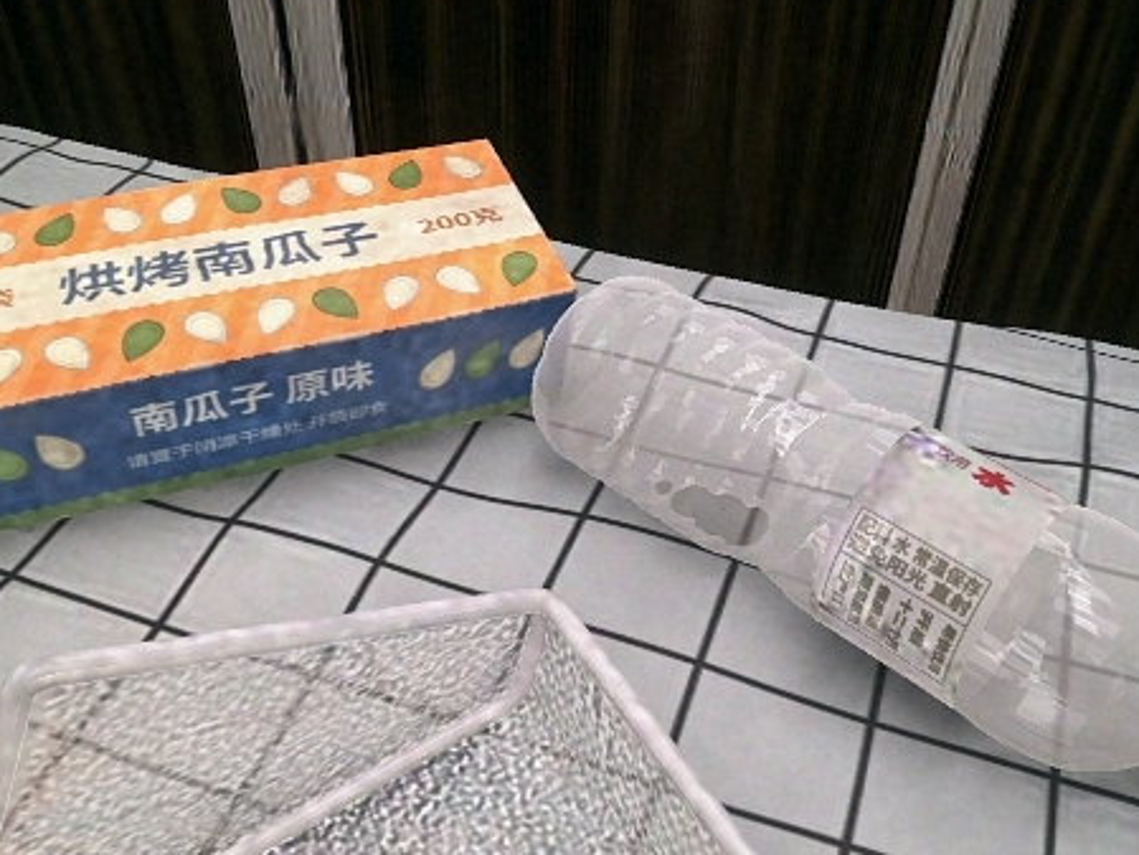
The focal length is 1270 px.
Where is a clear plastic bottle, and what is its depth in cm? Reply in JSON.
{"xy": [1028, 582], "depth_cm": 29.2}
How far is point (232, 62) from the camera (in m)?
0.752
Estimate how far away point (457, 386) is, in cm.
39.3
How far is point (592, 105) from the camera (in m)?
0.860
